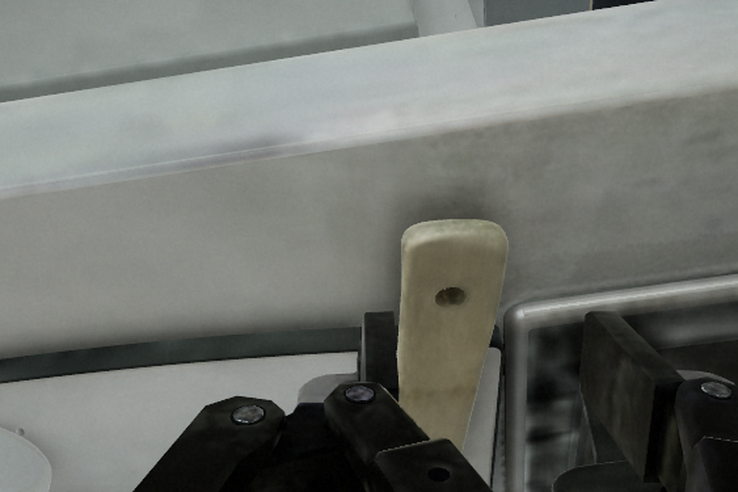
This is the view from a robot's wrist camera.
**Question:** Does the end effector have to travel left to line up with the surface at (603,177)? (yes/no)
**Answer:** No.

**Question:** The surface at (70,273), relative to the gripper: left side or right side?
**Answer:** Left.

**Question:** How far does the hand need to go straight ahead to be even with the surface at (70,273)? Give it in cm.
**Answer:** Approx. 2.6 cm.

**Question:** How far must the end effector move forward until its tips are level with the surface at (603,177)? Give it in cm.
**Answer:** Approx. 1.6 cm.

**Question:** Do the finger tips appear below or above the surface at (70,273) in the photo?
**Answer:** Below.

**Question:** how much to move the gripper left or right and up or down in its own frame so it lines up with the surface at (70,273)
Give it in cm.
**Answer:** 10.9 cm left, 1.0 cm up.

